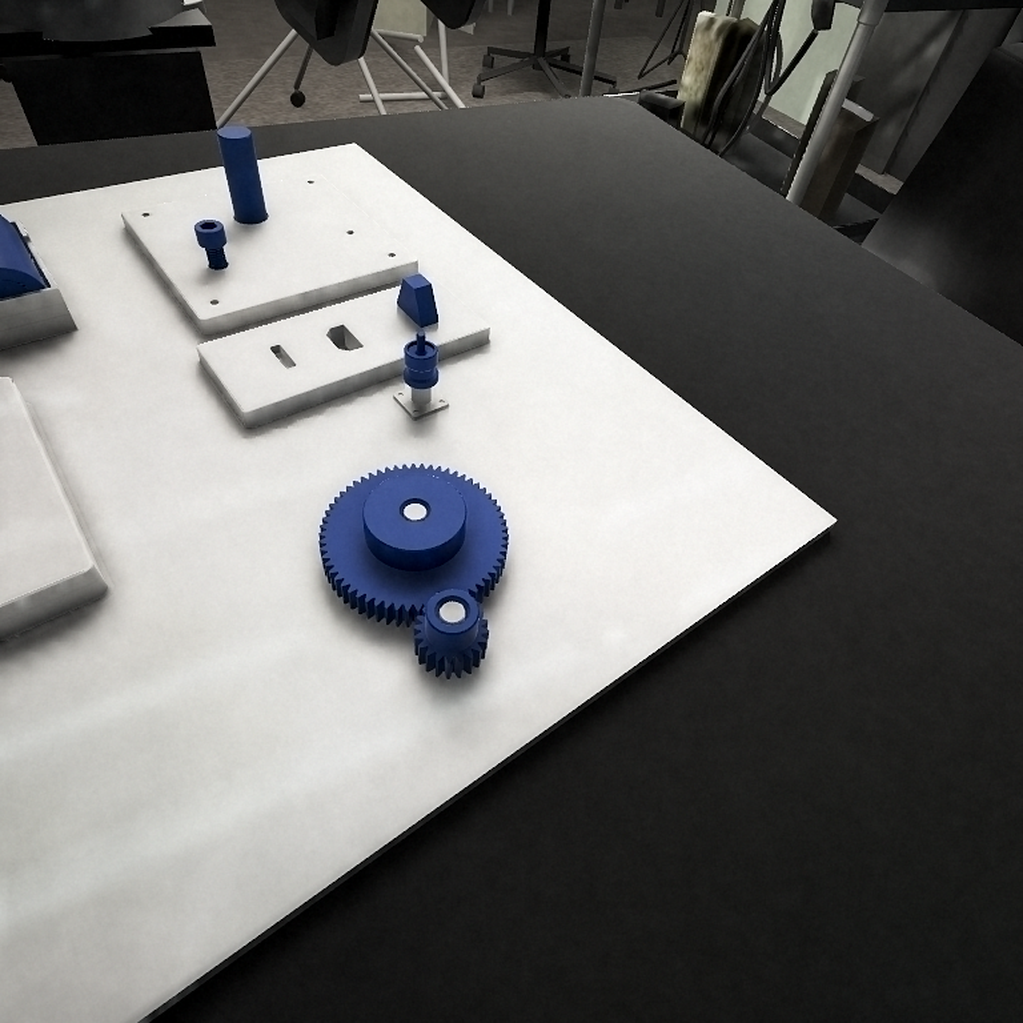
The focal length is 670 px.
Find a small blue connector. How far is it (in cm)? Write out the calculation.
Pixel: (413, 354)
Edges: (420, 332), (420, 388)
Span in pixels = 388 - 332 = 56 px
Actual span ~ 2.2 cm
Distance from the camera = focal length * actual span / span in pixels = 670 * 2.2 / 56 = 26.3 cm
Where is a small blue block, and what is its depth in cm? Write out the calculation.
Pixel: (421, 293)
Edges: (410, 275), (421, 327)
Span in pixels = sqrt((421 - 410)**2 + (327 - 275)**2) = 53 px
Actual span ~ 2.2 cm
Distance from the camera = focal length * actual span / span in pixels = 670 * 2.2 / 53 = 27.8 cm
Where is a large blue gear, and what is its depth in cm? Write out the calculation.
Pixel: (412, 568)
Edges: (325, 570), (501, 512)
Span in pixels = sqrt((501 - 325)**2 + (570 - 512)**2) = 185 px
Actual span ~ 6.2 cm
Distance from the camera = focal length * actual span / span in pixels = 670 * 6.2 / 185 = 22.5 cm
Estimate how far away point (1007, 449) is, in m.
0.307
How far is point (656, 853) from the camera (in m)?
0.180
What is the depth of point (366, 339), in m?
0.291
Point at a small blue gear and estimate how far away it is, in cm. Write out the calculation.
Pixel: (445, 648)
Edges: (451, 588), (451, 676)
Span in pixels = 676 - 588 = 88 px
Actual span ~ 2.7 cm
Distance from the camera = focal length * actual span / span in pixels = 670 * 2.7 / 88 = 20.6 cm
